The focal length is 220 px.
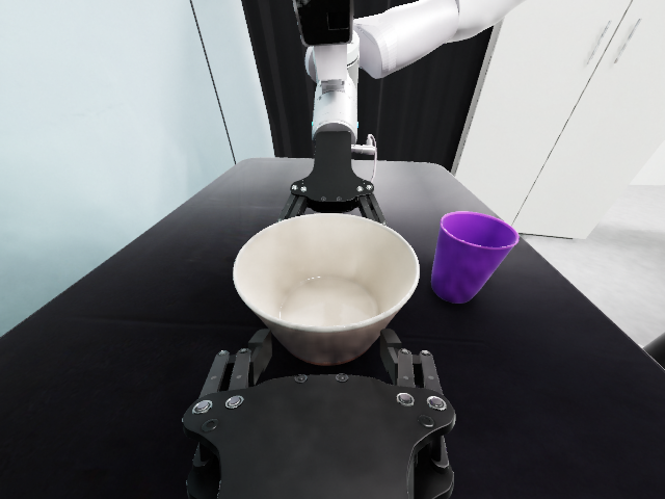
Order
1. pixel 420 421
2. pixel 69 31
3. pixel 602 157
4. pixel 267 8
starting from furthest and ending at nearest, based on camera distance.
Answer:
pixel 602 157, pixel 267 8, pixel 69 31, pixel 420 421

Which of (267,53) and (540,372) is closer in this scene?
(540,372)

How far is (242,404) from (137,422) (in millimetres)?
155

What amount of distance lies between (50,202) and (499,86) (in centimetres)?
175.6

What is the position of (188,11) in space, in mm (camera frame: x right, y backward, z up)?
(-511, -794, 843)

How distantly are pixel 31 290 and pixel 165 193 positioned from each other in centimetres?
40.2

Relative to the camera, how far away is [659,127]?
1093mm

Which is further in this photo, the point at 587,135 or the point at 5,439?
the point at 587,135

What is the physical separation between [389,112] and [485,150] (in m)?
0.62

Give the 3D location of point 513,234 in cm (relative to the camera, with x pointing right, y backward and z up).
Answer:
(16.1, -19.9, 1.3)

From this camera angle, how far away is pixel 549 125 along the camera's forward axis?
3.892 feet

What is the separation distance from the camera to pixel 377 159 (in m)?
1.58

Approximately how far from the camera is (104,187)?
1.856 feet

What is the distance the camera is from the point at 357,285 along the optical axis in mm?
228

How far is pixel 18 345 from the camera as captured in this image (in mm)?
212

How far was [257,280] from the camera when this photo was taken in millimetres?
179

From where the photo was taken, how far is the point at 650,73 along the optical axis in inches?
39.39
